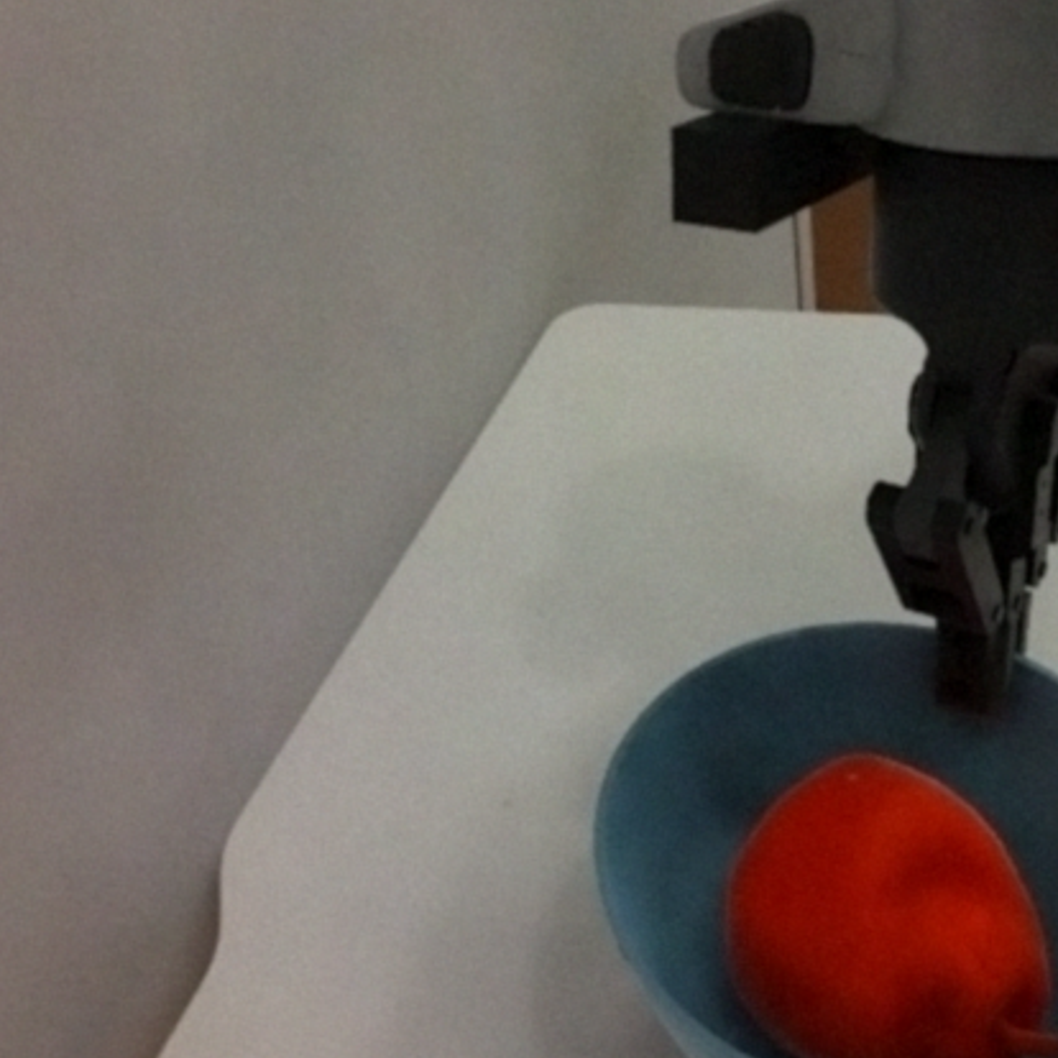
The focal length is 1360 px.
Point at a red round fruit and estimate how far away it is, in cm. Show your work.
Pixel: (819, 941)
Edge pixels: (736, 987), (1022, 885)
Size in pixels = √((1022 − 736)² + (987 − 885)²) = 304 px
Real size ≈ 8.1 cm
Distance from the camera = focal length × real size ÷ size in pixels = 1360 × 8.1 ÷ 304 = 36.2 cm
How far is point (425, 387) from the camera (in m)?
0.65
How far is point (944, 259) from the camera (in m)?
0.33
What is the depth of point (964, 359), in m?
0.33
